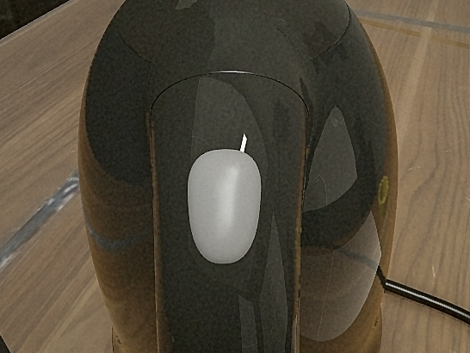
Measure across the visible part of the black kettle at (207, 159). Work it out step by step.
Actual size ~ 12.2 cm
Edges: (77, 144), (397, 182)
Size in pixels = sqrt((397 - 77)**2 + (182 - 144)**2) = 322 px
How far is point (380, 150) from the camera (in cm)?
16.6
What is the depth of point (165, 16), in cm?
14.4
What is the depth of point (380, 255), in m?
0.191
